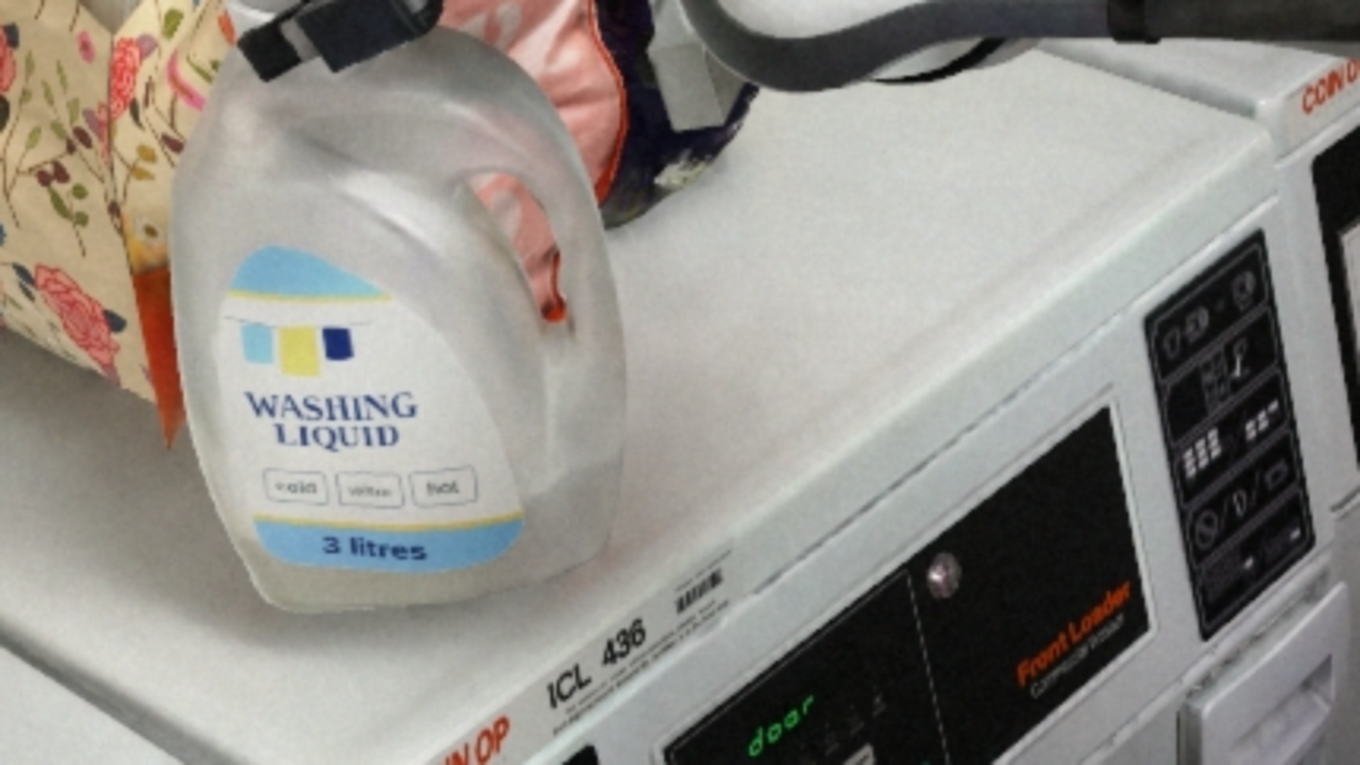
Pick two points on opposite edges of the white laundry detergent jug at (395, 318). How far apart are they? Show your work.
Real size ≈ 18.5 cm
Edges: (177, 339), (619, 297)
Size in pixels = √((619 − 177)² + (339 − 297)²) = 444 px
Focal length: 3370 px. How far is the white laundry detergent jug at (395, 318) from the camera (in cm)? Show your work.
Depth = focal length × real size ÷ size in pixels = 3370 × 18.5 ÷ 444 = 140.4 cm
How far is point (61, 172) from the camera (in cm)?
152.8
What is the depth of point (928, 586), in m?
1.603
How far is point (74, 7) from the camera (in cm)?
149.4
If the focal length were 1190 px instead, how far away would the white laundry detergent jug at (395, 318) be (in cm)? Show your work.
Depth = focal length × real size ÷ size in pixels = 1190 × 18.5 ÷ 444 = 49.6 cm
